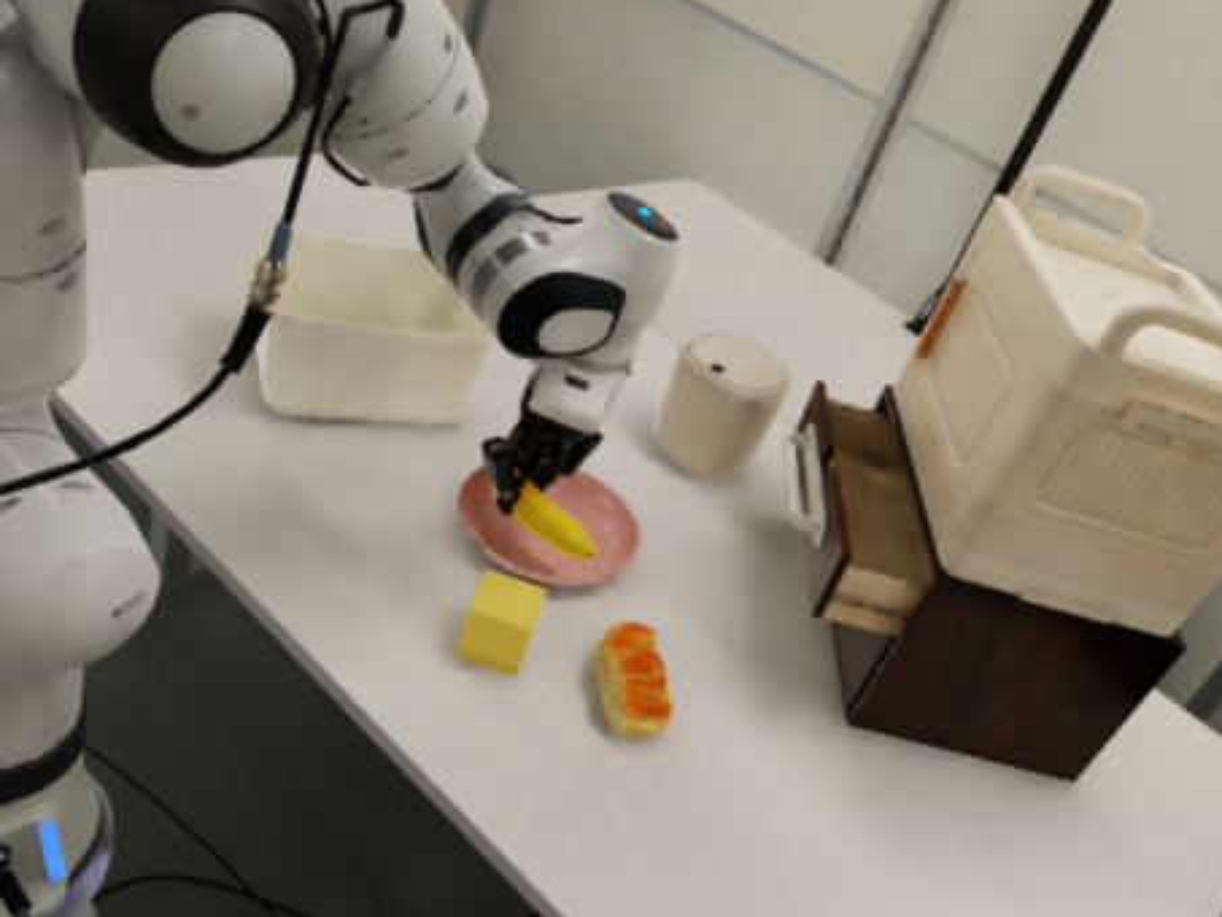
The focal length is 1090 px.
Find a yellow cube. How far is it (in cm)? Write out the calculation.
Pixel: (484, 629)
Edges: (483, 666), (515, 579)
Span in the image = sqrt((515 - 483)^2 + (666 - 579)^2) = 93 px
True span ≈ 8.3 cm
Depth = focal length * true span / span in the image = 1090 * 8.3 / 93 = 97.3 cm
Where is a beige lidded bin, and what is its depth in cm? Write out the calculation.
Pixel: (705, 397)
Edges: (685, 468), (748, 342)
Span in the image = sqrt((748 - 685)^2 + (468 - 342)^2) = 141 px
True span ≈ 18.1 cm
Depth = focal length * true span / span in the image = 1090 * 18.1 / 141 = 139.9 cm
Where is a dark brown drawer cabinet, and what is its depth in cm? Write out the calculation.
Pixel: (929, 637)
Edges: (782, 481), (1100, 751)
Span in the image = sqrt((1100 - 782)^2 + (751 - 481)^2) = 417 px
True span ≈ 42.7 cm
Depth = focal length * true span / span in the image = 1090 * 42.7 / 417 = 111.6 cm
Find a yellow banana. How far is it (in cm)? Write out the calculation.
Pixel: (530, 513)
Edges: (520, 497), (593, 559)
Span in the image = sqrt((593 - 520)^2 + (559 - 497)^2) = 96 px
True span ≈ 9.8 cm
Depth = focal length * true span / span in the image = 1090 * 9.8 / 96 = 111.3 cm
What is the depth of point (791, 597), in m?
1.24
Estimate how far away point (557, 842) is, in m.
0.88
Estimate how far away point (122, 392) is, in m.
1.13
